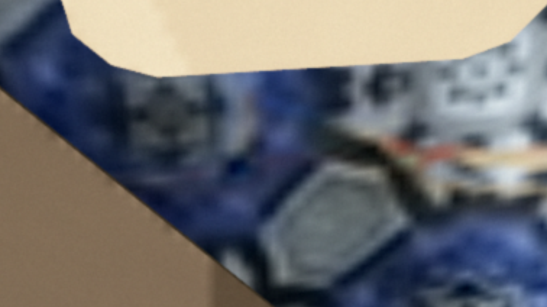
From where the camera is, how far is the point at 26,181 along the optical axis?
0.124 metres

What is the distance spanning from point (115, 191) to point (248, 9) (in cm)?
4.0

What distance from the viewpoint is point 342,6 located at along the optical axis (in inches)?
3.65

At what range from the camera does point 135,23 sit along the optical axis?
0.306 ft

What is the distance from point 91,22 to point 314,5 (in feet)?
0.065

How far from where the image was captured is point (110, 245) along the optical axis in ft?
0.424

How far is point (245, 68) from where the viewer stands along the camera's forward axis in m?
0.096

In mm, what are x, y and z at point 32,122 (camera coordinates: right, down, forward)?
(-27, -4, 120)

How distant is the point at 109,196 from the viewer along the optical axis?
0.126m

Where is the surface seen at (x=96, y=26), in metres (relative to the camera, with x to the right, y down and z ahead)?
(-0.016, -0.011, 0.093)

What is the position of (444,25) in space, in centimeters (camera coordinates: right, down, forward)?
(1.6, -1.2, 9.4)

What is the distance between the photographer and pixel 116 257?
5.13 inches

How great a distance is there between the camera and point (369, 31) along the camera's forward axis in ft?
0.309

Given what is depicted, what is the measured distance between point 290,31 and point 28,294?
0.189ft

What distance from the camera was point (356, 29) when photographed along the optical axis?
0.094m
